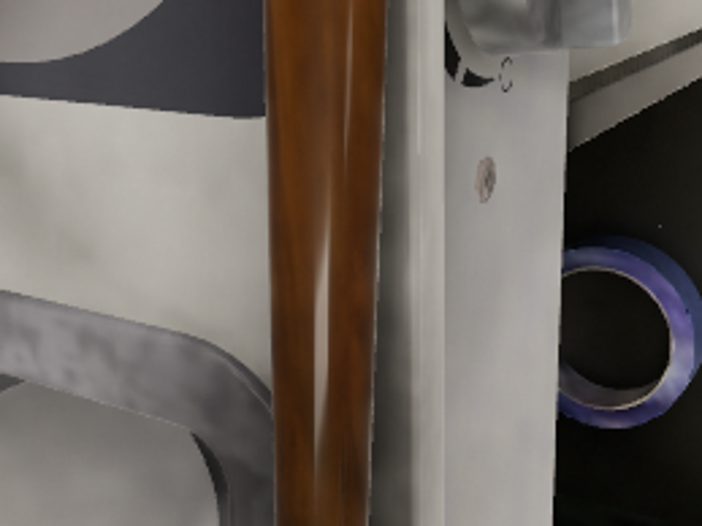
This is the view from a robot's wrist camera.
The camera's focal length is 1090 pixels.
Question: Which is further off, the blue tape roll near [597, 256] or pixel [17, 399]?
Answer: The blue tape roll near [597, 256].

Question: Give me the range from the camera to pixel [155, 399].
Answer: 18.2 centimeters.

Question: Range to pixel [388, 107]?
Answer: 14.8 centimeters.

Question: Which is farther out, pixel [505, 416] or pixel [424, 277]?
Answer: Pixel [505, 416].

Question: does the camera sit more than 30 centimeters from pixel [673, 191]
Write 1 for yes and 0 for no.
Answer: 1

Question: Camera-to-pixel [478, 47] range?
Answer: 19.4 centimeters.

